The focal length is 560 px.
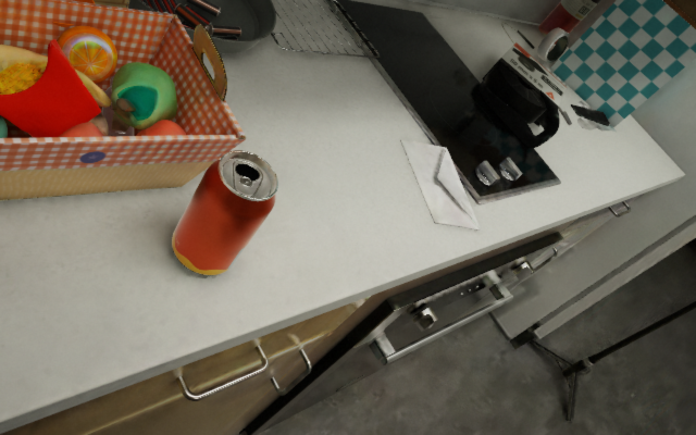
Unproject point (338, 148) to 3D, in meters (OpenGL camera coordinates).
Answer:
(-0.013, 0.096, -0.776)

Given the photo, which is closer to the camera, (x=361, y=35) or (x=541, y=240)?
(x=361, y=35)

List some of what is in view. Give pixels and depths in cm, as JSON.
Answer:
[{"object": "red soda can", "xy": [213, 237], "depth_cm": 48.5}, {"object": "white paper", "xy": [434, 179], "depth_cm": 85.0}, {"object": "red toy french fries", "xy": [63, 99], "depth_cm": 48.4}]

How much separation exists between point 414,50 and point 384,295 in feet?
1.738

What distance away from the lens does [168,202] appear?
0.566m

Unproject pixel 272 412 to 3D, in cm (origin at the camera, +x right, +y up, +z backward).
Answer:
(-15.2, -39.4, -112.1)

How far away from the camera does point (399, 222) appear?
2.451 feet

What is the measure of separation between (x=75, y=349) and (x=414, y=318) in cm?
62.2

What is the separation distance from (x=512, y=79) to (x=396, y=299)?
57.2cm

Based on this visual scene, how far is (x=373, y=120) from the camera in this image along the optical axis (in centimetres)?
87.0

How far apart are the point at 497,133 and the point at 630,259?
964 mm

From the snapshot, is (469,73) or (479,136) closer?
(479,136)

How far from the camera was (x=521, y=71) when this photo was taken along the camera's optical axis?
119.9cm

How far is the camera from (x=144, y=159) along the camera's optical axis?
0.498 m

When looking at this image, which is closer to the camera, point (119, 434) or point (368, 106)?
point (119, 434)

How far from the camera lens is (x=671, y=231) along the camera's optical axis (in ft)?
5.425

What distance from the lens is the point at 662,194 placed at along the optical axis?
5.422 feet

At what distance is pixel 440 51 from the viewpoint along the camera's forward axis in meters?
1.161
